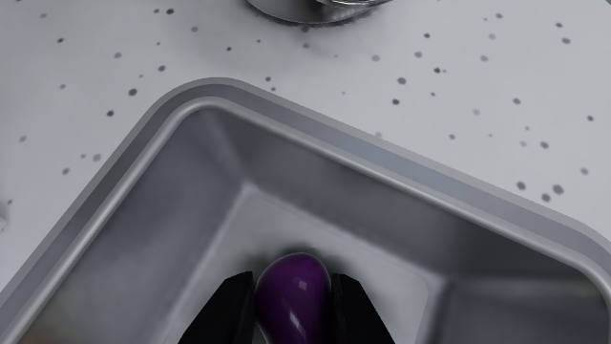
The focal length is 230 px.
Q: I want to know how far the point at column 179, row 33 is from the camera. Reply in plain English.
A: Looking through the camera, the point at column 179, row 33 is about 10.7 centimeters away.
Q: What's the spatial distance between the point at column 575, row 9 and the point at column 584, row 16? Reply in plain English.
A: The distance separating the point at column 575, row 9 and the point at column 584, row 16 is roughly 0.5 centimeters.
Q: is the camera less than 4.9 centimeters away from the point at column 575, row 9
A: no
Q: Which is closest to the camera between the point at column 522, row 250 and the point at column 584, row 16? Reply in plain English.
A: In this photo, of the point at column 522, row 250 and the point at column 584, row 16, the one closer to the camera is the point at column 522, row 250.
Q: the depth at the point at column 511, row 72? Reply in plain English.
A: From the look of it, the point at column 511, row 72 is 9.6 centimeters from the camera.
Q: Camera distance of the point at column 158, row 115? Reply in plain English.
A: The point at column 158, row 115 sits 9.3 centimeters from the camera.
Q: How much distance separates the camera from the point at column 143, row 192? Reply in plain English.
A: Looking through the camera, the point at column 143, row 192 is about 8.9 centimeters away.
